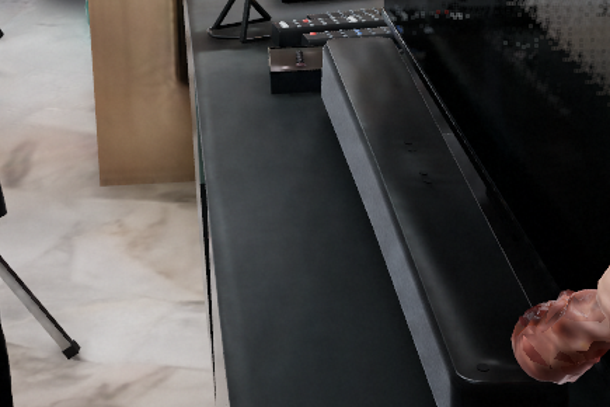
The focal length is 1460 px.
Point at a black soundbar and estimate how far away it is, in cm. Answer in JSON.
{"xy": [480, 305], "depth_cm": 121.7}
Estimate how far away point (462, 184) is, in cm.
143.7
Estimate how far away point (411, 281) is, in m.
1.282
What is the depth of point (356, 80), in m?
1.709
